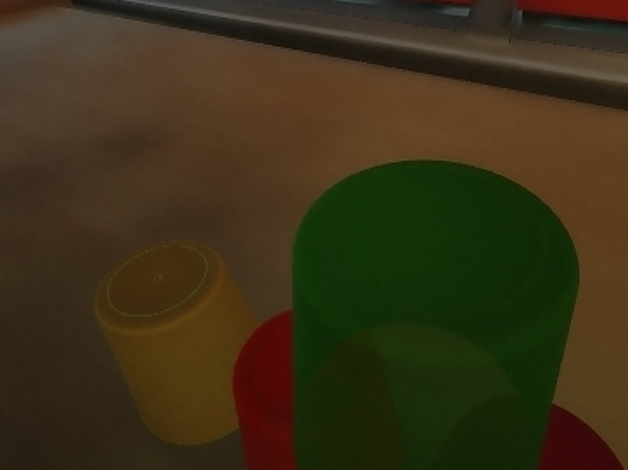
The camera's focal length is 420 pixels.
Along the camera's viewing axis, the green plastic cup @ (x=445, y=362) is 60mm out.
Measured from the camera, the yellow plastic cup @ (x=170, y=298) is 186mm away.
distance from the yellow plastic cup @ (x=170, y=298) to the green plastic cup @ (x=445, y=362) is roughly 148mm
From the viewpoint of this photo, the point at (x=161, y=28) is 793mm away.
